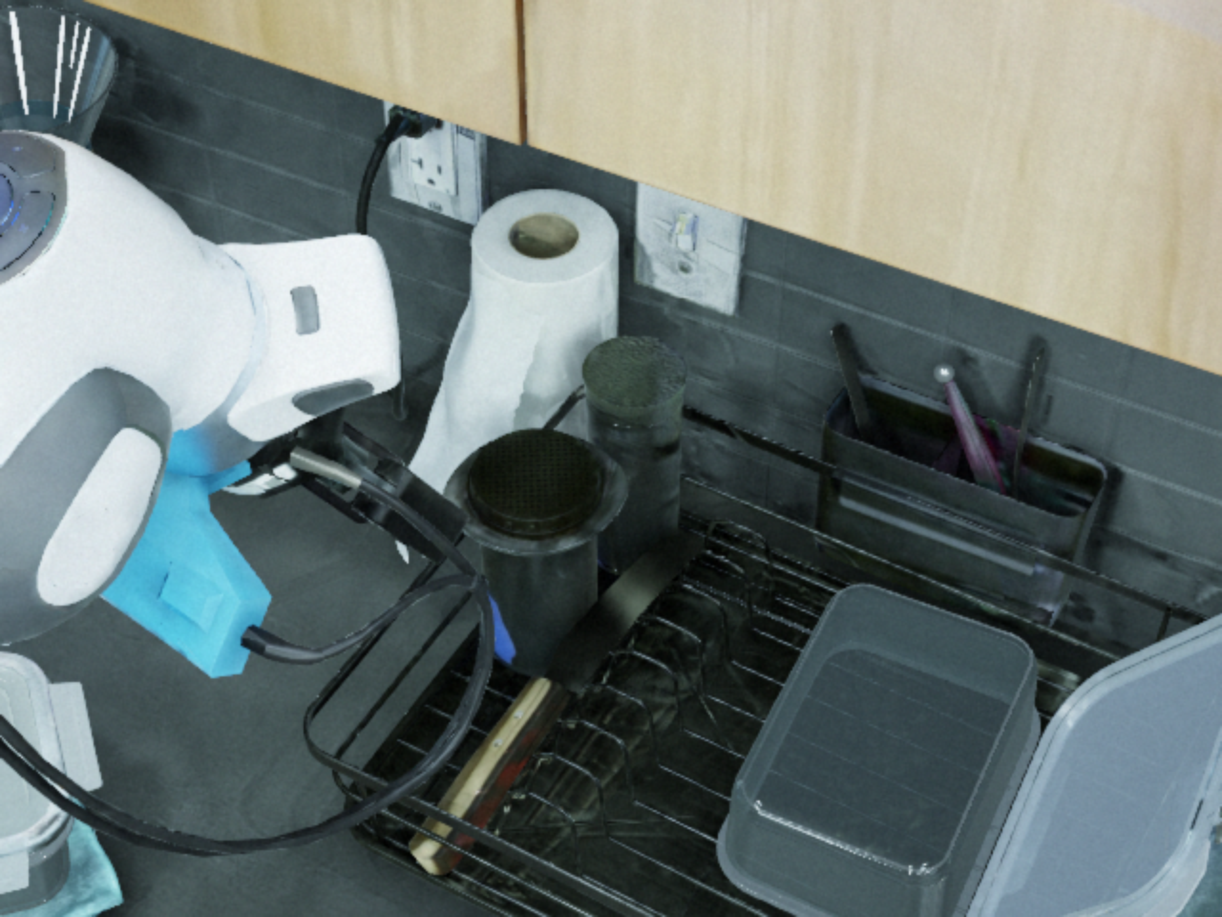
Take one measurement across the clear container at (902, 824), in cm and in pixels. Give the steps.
Physical span ≈ 14.1 cm
Edge pixels: (767, 717), (1005, 817)
Span in the image = √((1005 − 767)² + (817 − 717)²) = 258 px
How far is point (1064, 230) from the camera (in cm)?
75.6
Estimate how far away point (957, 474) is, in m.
1.29
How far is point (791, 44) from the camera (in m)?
0.76
